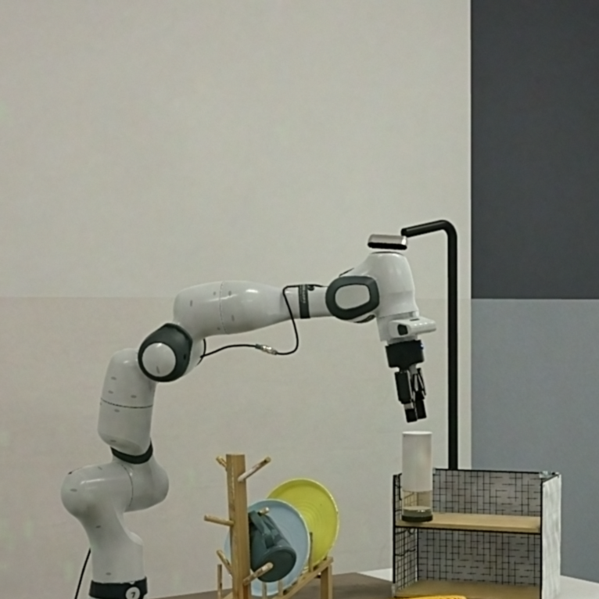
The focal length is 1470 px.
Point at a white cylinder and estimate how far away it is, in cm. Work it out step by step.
Location: (419, 505)
Endpoints: (417, 431), (417, 522)
Size in the image = 522 - 431 = 91 px
Real size ≈ 18.2 cm
Depth = focal length * real size / size in the image = 1470 * 18.2 / 91 = 294.0 cm
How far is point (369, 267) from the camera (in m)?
2.938
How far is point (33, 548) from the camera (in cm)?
349.8
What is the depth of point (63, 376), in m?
3.527
